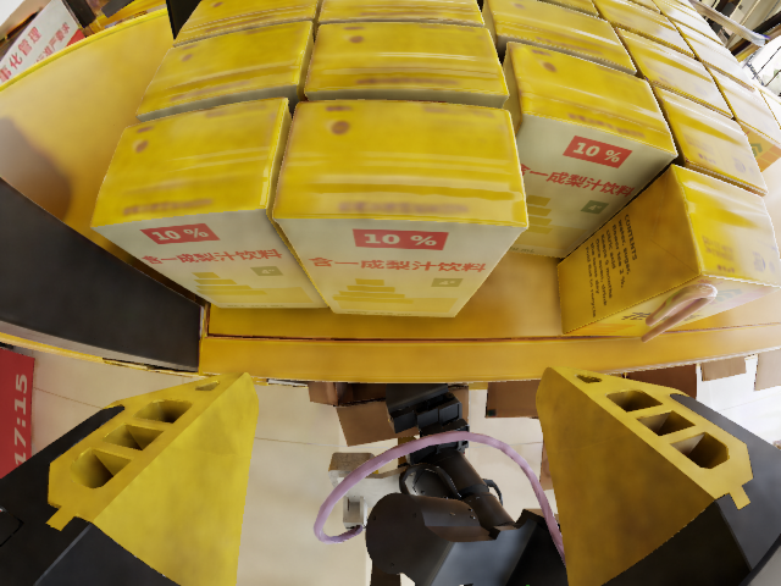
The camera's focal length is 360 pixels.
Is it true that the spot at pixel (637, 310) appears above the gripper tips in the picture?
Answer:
Yes
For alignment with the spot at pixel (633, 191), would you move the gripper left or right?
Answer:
Right
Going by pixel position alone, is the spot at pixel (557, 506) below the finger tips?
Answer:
Yes
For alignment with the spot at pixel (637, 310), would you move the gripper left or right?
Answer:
Right
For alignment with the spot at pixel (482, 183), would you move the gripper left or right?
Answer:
Right
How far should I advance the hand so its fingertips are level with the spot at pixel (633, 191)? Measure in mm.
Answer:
54 mm
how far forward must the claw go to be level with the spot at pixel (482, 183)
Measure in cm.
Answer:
2.0 cm
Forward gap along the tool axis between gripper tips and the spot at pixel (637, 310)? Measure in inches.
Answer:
1.3 in
